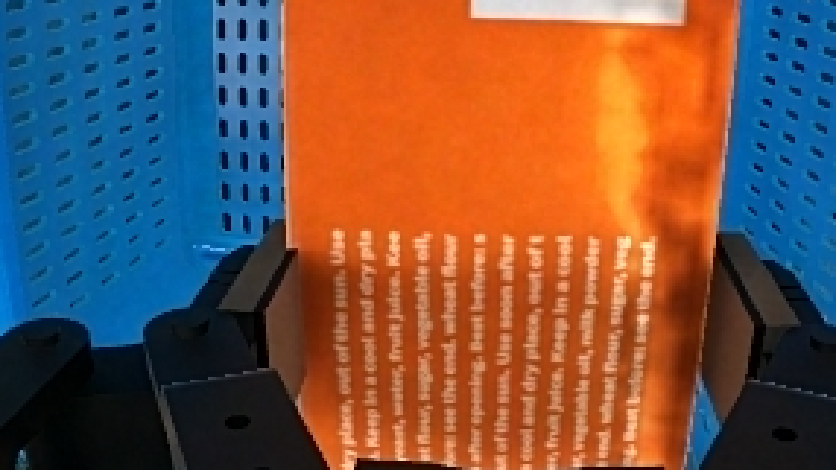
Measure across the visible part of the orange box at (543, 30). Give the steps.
Physical span ≈ 6.4 cm
Edges: (281, 18), (736, 39)
Span in pixels = √((736 - 281)² + (39 - 18)²) = 455 px
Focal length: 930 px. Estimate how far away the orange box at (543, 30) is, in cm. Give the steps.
Depth = focal length × physical span / span in pixels = 930 × 6.4 / 455 = 13.1 cm
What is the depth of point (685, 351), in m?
0.141
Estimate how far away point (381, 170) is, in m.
0.133
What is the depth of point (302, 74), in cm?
12.8
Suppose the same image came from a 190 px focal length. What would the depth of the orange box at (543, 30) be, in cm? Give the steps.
Depth = focal length × physical span / span in pixels = 190 × 6.4 / 455 = 2.7 cm
